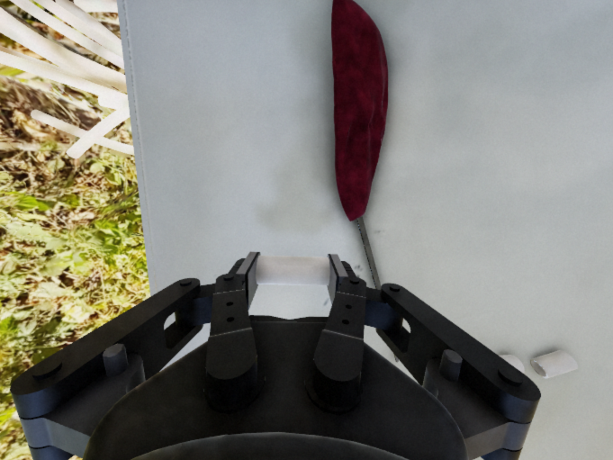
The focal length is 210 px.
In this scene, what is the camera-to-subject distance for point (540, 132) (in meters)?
0.200

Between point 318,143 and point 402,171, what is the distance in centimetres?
8.4

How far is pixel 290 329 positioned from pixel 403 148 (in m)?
0.190

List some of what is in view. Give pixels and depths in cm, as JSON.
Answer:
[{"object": "cloth-wrapped hacksaw blade", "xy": [354, 84], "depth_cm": 15.2}, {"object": "short white pipe segment", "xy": [317, 275], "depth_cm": 14.0}]

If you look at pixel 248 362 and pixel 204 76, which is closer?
pixel 248 362

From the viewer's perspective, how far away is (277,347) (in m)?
0.069

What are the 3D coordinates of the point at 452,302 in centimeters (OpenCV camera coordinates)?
(16.0, 7.8, 24.3)

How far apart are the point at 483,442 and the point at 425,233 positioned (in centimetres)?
18.7

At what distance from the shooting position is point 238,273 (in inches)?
4.57

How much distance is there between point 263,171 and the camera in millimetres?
196

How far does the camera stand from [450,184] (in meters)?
0.208

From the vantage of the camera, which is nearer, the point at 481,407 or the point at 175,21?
the point at 481,407

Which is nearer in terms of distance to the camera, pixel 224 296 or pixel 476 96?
pixel 224 296

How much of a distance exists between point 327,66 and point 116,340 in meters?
0.218

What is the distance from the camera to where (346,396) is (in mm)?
51

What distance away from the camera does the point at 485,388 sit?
0.203 feet

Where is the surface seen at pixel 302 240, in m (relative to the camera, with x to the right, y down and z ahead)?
(-0.004, 0.009, 0.216)

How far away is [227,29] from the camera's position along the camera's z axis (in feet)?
0.543
